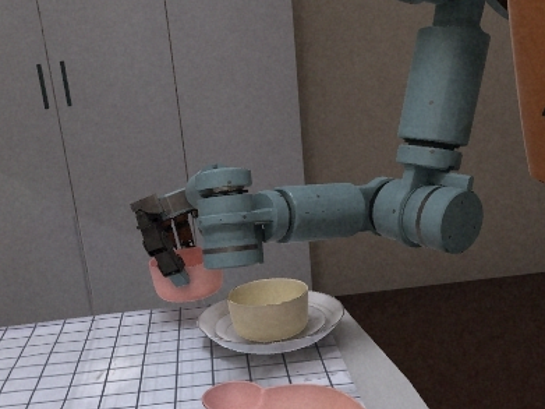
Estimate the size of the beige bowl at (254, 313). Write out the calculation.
Actual span: about 10.2 cm
Edges: (230, 314), (307, 306)
Apparent span = sqrt((307 - 230)^2 + (314 - 306)^2) = 77 px
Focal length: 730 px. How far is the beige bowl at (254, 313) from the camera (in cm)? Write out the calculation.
Depth = focal length * actual span / apparent span = 730 * 10.2 / 77 = 96.7 cm
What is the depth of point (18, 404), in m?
0.92
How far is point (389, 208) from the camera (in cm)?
87.7
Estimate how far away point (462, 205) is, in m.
0.83
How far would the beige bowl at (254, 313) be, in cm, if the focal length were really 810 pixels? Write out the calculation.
Depth = focal length * actual span / apparent span = 810 * 10.2 / 77 = 107.3 cm
